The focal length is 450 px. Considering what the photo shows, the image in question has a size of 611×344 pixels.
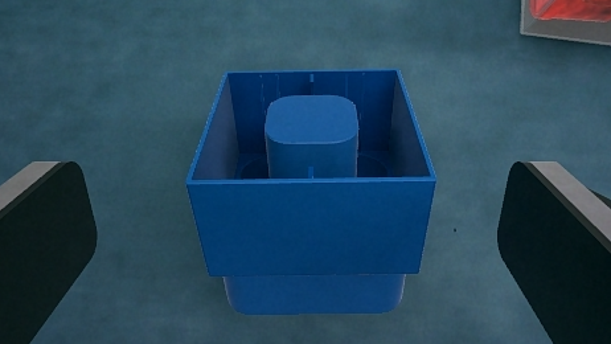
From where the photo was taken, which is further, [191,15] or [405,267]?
[191,15]

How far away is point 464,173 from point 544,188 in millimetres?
132

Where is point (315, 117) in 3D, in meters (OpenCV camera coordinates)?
(0.003, -0.017, 0.136)

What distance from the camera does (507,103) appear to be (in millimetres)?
208

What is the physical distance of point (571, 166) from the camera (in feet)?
0.66

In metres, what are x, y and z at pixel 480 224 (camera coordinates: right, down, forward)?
(0.078, 0.023, 0.199)

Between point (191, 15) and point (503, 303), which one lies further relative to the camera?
point (191, 15)

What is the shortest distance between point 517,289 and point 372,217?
0.11m

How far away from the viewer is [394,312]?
0.635 feet

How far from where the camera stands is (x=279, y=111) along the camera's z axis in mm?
139

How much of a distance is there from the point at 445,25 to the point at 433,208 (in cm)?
8.9

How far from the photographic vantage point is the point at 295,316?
19.5 centimetres

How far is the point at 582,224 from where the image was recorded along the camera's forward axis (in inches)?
2.54

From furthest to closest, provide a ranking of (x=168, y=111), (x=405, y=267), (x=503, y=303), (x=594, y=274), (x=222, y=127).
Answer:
(x=168, y=111)
(x=503, y=303)
(x=222, y=127)
(x=405, y=267)
(x=594, y=274)

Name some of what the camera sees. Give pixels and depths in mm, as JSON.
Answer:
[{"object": "toy block", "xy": [324, 220], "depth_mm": 120}]

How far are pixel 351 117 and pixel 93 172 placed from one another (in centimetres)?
13.4

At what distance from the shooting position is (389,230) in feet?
0.40

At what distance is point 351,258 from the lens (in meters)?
0.13
